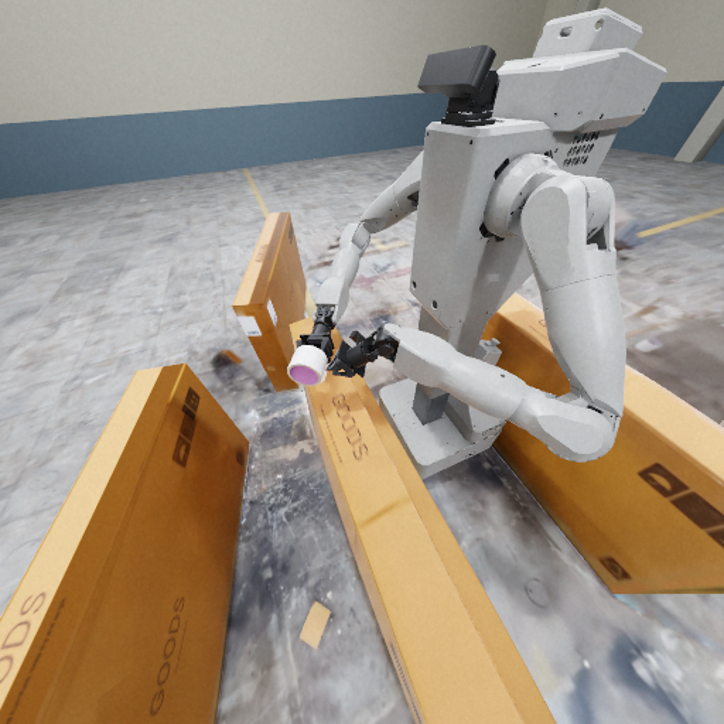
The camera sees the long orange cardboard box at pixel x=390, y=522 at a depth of 601 millimeters.
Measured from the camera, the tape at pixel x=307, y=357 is 723 millimeters away.
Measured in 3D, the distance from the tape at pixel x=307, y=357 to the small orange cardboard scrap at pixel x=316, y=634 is 1118 millimeters.
